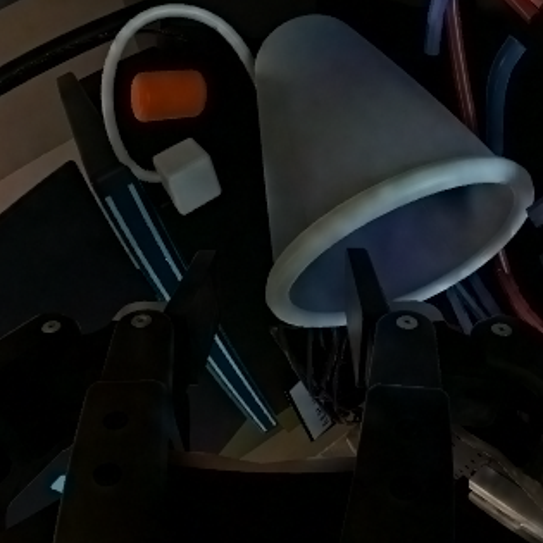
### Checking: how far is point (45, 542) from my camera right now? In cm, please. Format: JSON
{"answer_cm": 3.6}

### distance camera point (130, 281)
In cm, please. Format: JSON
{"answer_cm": 27.1}

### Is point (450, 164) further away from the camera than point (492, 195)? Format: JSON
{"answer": false}

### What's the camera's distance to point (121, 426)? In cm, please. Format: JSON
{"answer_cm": 4.7}

